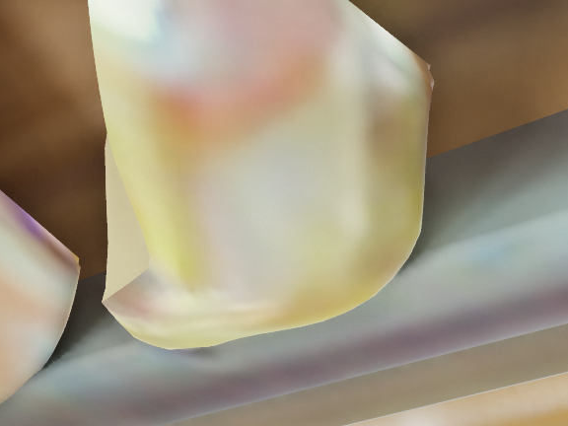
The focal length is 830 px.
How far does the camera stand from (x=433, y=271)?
13.5 centimetres

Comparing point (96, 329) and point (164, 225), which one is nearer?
point (164, 225)

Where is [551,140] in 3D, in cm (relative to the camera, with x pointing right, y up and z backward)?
(4.5, 1.2, -14.1)

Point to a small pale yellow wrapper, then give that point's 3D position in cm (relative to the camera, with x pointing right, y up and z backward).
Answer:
[255, 99], at (-0.3, 1.3, -9.7)

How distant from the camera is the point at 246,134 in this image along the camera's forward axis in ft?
0.329

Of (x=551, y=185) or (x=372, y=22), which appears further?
(x=551, y=185)

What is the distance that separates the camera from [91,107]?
0.153 meters

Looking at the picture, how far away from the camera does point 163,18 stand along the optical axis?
0.086m

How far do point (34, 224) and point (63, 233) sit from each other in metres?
0.028

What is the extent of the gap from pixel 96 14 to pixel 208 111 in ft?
0.058

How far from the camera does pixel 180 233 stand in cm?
10.9

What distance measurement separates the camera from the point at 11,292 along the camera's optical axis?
14.7 centimetres

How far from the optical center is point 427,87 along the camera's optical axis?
0.111m

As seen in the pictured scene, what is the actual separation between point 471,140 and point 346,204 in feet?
0.147

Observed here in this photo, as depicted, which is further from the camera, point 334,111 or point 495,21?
point 495,21

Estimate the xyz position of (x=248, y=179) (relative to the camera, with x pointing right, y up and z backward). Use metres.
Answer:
(-0.004, 0.004, -0.105)

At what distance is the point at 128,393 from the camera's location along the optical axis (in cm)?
16.2
